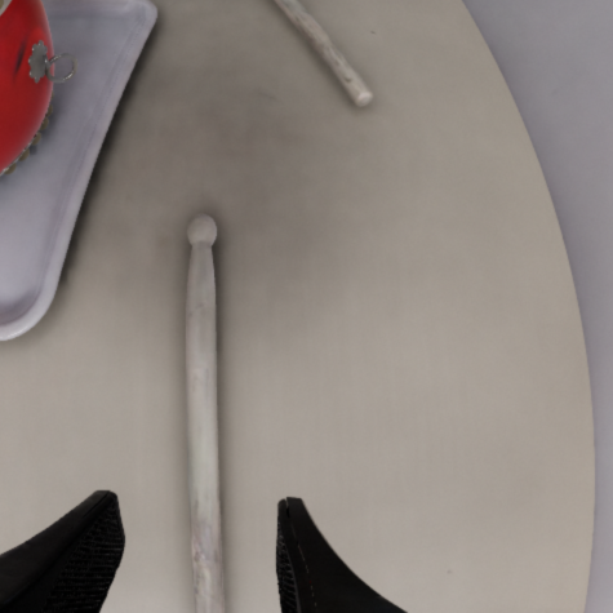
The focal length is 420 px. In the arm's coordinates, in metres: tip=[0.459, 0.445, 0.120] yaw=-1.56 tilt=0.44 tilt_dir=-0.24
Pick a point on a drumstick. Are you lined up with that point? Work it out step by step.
Drumstick: pixel (200, 341)
Spot straight below the gripper: (200, 488)
Offset right in the picture ≈ -0.001 m
Offset up in the picture ≈ 0.066 m
Picture right, in the arm's axes = (cos(yaw), sin(yaw)) = (cos(-1.56), sin(-1.56)) = (0.011, -1.000)
Picture up, in the arm's axes = (-sin(yaw), cos(yaw)) = (1.000, 0.011)
Move = offset right · picture right + offset up · picture up = -0.001 · (0.011, -1.000) + 0.066 · (1.000, 0.011) = (0.066, 0.002) m
Goal = tip + move = (0.459, 0.445) + (0.066, 0.002) = (0.525, 0.447) m
Length of the move = √(0.066² + 0.002²) = 0.066 m
Lined up (within 0.02 m)? 0.066 ≥ 0.02, so no
